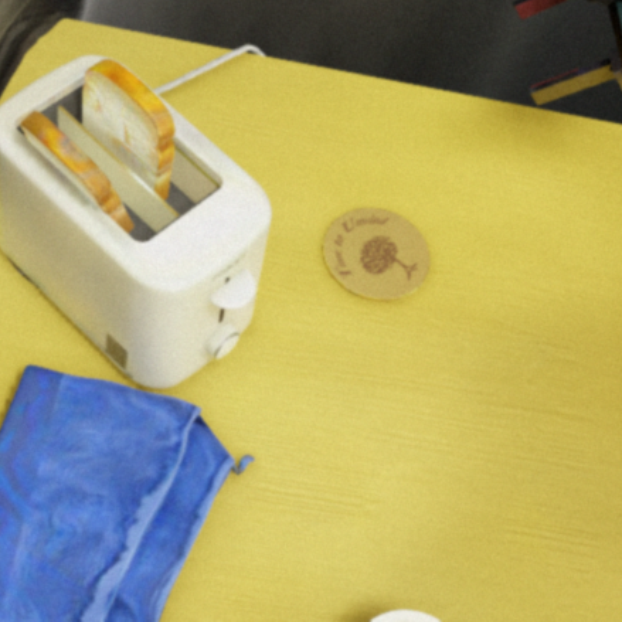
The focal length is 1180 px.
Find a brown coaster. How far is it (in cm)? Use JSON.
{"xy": [374, 252], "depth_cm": 105.5}
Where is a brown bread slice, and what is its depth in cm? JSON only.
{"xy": [105, 200], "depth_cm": 84.1}
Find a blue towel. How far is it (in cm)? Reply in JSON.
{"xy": [87, 471], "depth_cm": 88.8}
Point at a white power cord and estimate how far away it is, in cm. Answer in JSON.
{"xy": [163, 87], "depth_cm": 110.1}
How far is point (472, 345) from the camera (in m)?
1.022
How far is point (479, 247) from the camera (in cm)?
107.8
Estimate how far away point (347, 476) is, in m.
0.944
